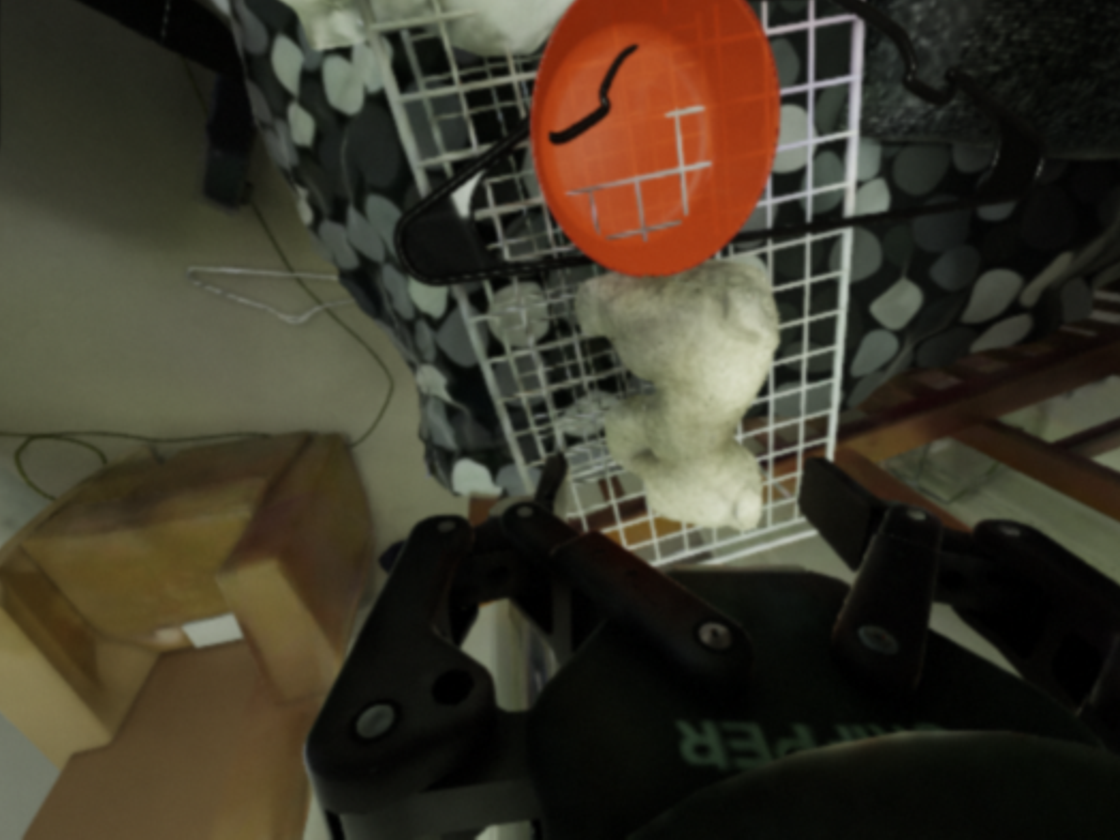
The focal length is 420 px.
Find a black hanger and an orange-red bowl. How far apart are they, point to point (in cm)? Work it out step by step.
Black hanger: at (1018, 174), depth ≈ 28.4 cm
Orange-red bowl: at (738, 129), depth ≈ 22.0 cm
Offset in the image plane ≈ 20.9 cm
Depth offset = 28.4 − 22.0 = 6.4 cm
Straight-line distance = √(offset in the image plane² + depth offset²) = √(20.9² + 6.4²) = 21.9 cm
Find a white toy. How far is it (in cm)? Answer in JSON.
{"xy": [687, 441], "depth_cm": 23.0}
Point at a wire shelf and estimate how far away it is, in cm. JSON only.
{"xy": [689, 552], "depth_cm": 37.3}
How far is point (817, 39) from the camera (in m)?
0.525
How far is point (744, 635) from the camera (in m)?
0.066
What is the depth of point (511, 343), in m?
0.618
